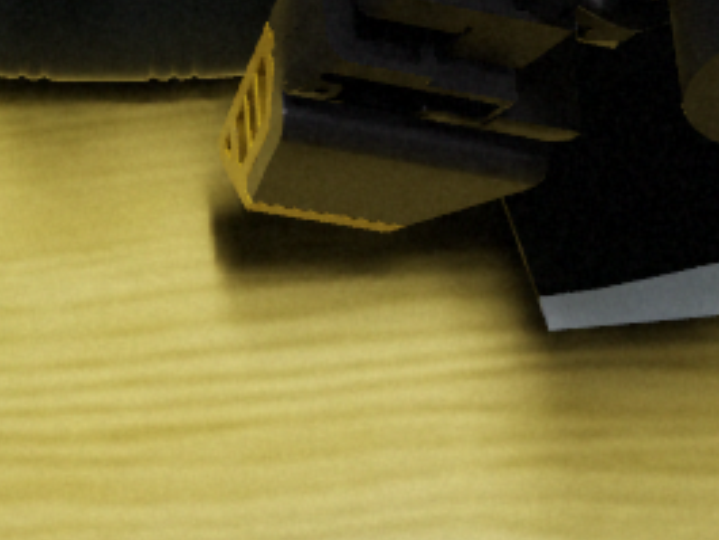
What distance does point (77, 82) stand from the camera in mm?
654

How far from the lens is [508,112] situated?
56.4 cm

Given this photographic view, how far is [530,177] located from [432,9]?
0.060 m

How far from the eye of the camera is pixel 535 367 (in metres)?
0.633

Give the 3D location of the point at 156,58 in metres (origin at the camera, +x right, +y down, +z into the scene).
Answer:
(-0.043, -0.045, 0.629)

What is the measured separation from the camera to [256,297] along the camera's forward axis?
637 mm

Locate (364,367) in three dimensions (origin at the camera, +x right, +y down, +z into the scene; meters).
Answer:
(0.001, 0.021, 0.632)

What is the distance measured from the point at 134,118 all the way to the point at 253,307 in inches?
2.02

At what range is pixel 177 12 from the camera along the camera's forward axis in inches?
24.51

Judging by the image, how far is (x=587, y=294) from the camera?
62.3 cm

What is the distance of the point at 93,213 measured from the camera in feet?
2.108

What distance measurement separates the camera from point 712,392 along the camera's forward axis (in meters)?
0.633

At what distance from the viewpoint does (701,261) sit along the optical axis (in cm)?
62.9

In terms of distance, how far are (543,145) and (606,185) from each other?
55mm

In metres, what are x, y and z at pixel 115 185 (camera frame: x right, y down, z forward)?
(-0.053, -0.018, 0.645)
